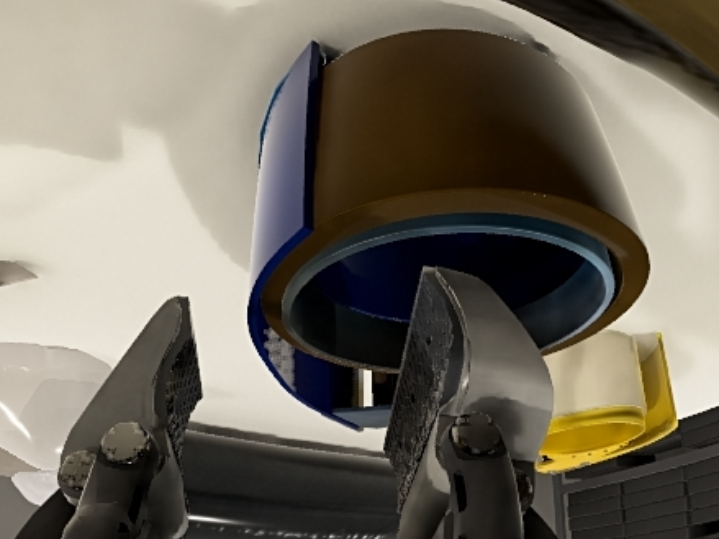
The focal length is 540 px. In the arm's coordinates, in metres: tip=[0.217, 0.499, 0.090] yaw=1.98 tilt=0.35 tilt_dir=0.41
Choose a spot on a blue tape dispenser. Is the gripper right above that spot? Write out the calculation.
Blue tape dispenser: pixel (289, 131)
Spot straight below the gripper: (305, 168)
Gap right in the picture ≈ -0.004 m
Gap up in the picture ≈ 0.034 m
Picture right, in the arm's axes = (cos(yaw), sin(yaw)) = (cos(1.98), sin(1.98)) = (-0.398, 0.917)
Picture up, in the arm's axes = (-sin(yaw), cos(yaw)) = (-0.917, -0.398)
Move = gap right × picture right + gap up × picture up = -0.004 × (-0.398, 0.917) + 0.034 × (-0.917, -0.398) = (-0.030, -0.017) m
Goal = tip + move = (0.217, 0.499) + (-0.030, -0.017) = (0.187, 0.482) m
Distance to move = √((-0.030)² + (-0.017)²) = 0.034 m
Lined up (within 0.02 m)? 0.034 ≥ 0.02, so no
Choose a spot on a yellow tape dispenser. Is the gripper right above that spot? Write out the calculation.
Yellow tape dispenser: pixel (626, 430)
Spot straight below the gripper: (305, 168)
Gap right in the picture ≈ 0.199 m
Gap up in the picture ≈ -0.167 m
Picture right, in the arm's axes = (cos(yaw), sin(yaw)) = (cos(1.98), sin(1.98)) = (-0.398, 0.917)
Picture up, in the arm's axes = (-sin(yaw), cos(yaw)) = (-0.917, -0.398)
Move = gap right × picture right + gap up × picture up = 0.199 × (-0.398, 0.917) + (-0.167) × (-0.917, -0.398) = (0.074, 0.249) m
Goal = tip + move = (0.217, 0.499) + (0.074, 0.249) = (0.291, 0.748) m
Distance to move = √(0.074² + 0.249²) = 0.260 m
Lined up (within 0.02 m)? 0.260 ≥ 0.02, so no
